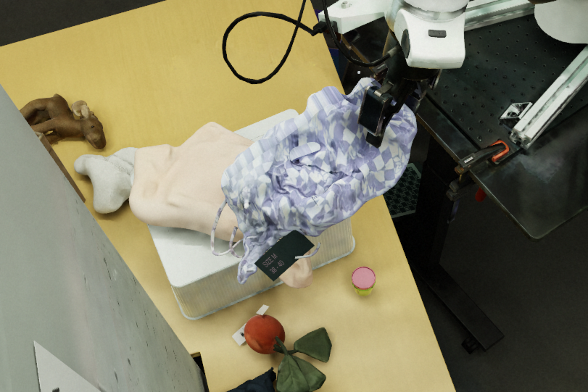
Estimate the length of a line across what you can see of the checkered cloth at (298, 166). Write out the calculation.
Actual size ≈ 17.0 cm
Edges: (267, 130), (344, 219)
Apparent size = √((344 - 267)² + (219 - 130)²) = 118 px
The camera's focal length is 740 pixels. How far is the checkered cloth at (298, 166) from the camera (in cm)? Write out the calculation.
Depth = focal length × actual size / apparent size = 740 × 17.0 / 118 = 106.6 cm
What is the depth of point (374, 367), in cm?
141.8
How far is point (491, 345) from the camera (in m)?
2.073
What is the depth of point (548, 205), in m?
1.330
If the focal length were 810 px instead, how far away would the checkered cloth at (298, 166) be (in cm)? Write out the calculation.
Depth = focal length × actual size / apparent size = 810 × 17.0 / 118 = 116.7 cm
